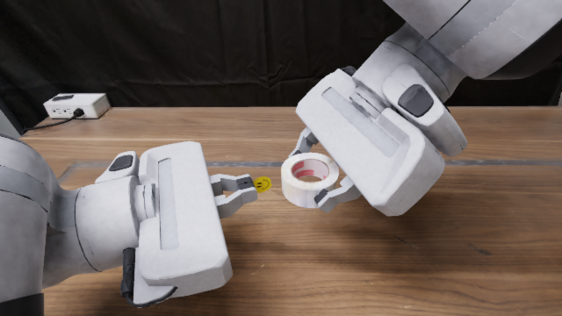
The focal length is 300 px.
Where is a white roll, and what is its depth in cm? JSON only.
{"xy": [306, 199], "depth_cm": 32.2}
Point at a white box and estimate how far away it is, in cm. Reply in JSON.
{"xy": [94, 104], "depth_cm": 79.5}
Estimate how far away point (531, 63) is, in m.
0.191
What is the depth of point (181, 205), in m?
0.298
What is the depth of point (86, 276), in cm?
43.2
